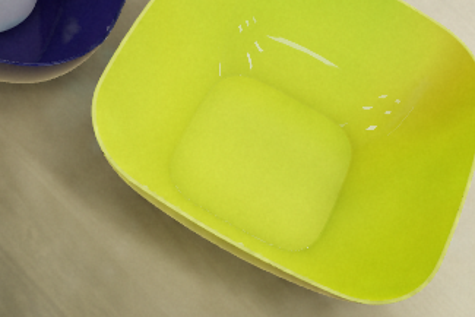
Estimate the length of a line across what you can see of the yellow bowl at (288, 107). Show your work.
True size: about 20.2 cm
Edges: (133, 24), (463, 207)
Apparent size = sqrt((463 - 133)^2 + (207 - 24)^2) = 377 px
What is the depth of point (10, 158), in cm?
38.9
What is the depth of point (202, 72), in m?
0.43
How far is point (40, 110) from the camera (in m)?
0.41
